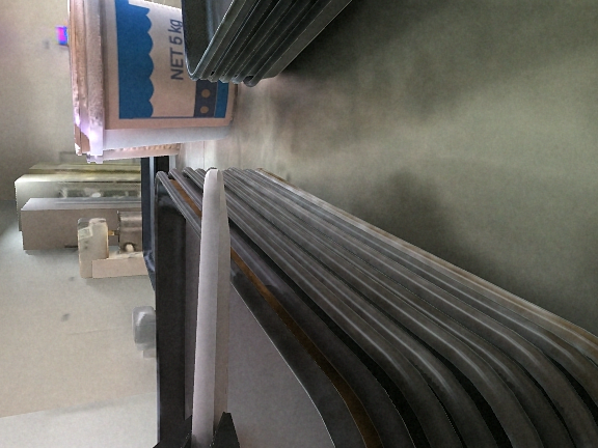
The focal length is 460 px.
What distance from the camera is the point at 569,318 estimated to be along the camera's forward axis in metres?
0.179

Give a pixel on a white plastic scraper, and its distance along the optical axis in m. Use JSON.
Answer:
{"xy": [215, 199], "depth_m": 0.085}

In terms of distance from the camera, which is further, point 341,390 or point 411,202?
point 411,202

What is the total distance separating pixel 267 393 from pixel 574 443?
0.142 metres

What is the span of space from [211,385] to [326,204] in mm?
234

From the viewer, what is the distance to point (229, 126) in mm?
602

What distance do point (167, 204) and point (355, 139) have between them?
0.205m

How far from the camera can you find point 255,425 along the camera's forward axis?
9.93 inches

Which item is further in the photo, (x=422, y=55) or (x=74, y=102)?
(x=74, y=102)

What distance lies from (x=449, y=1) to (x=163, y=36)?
0.387m

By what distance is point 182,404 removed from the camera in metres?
0.492

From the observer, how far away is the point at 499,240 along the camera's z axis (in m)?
0.207

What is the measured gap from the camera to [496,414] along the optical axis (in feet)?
0.384

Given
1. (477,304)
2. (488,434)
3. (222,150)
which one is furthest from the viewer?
(222,150)

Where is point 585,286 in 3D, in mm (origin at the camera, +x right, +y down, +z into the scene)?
(106, 23, 172)

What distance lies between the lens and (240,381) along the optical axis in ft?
0.913

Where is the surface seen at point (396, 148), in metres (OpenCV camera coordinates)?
(0.058, -0.045, 0.275)

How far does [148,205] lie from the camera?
1525 mm

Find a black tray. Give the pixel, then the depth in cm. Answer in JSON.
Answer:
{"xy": [510, 414], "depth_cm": 11.4}
